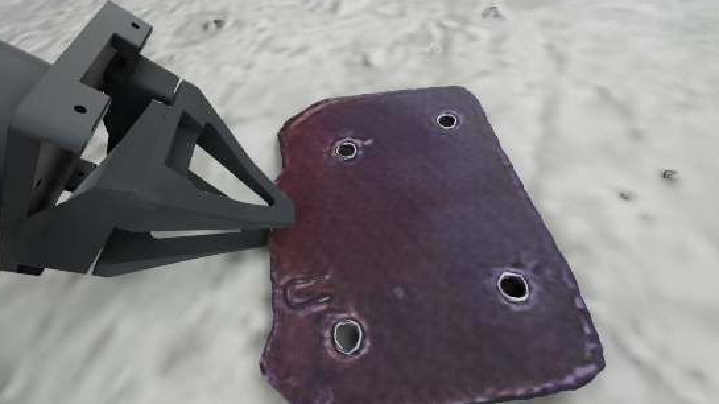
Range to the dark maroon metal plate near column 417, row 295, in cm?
14.6cm
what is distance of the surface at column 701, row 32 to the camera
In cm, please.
26.9cm
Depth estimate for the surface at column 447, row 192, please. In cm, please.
17.9cm
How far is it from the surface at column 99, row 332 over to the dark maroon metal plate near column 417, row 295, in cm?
17.0cm
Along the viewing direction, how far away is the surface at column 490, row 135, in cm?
20.2cm
